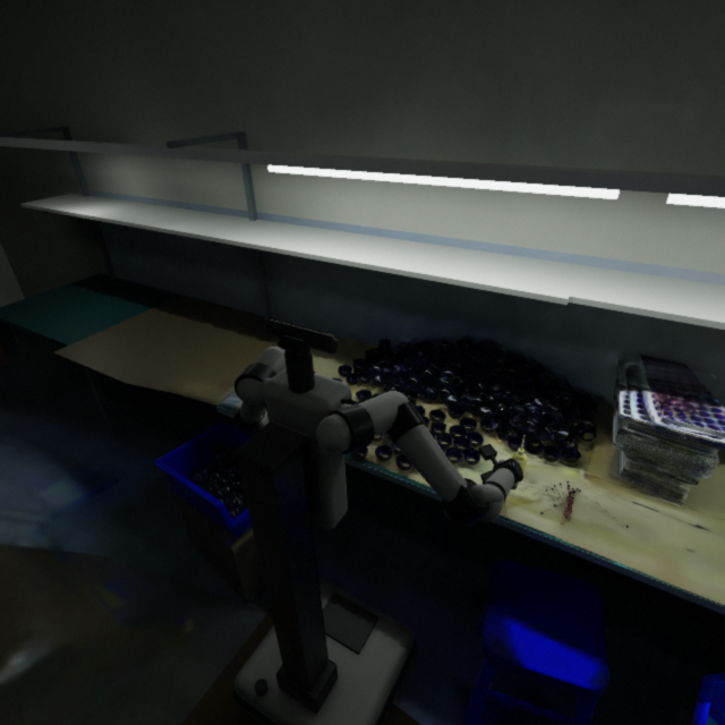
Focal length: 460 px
Can you tell me whether the carton at (247, 585) or the blue stool at (552, 639) is closer to the camera?
Answer: the blue stool
In this picture, how far from the camera is the point at (416, 718)?
Answer: 160 centimeters
I need to know if the point at (54, 612) is closer than 100 centimeters to the camera. True or false?
Answer: false
How far back from the lens is the point at (322, 31)?
Answer: 178 centimeters
Could you estimate how far the point at (340, 659) is from the camera?
Answer: 159 centimeters
What's the depth of the point at (453, 576) in this frame?
Answer: 205 centimeters
